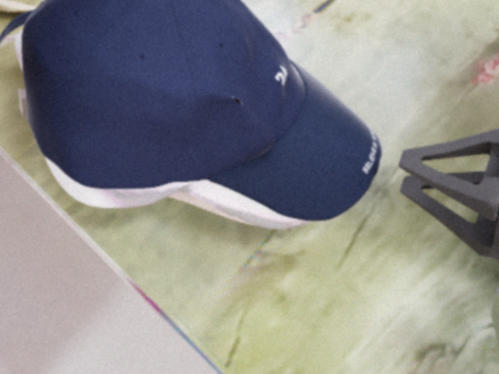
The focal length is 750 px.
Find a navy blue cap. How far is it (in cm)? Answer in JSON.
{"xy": [94, 60], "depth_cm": 49.7}
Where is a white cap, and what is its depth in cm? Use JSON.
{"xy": [251, 208], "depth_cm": 55.1}
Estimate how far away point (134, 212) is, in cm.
60.2
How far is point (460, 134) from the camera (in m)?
0.65
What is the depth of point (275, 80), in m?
0.54
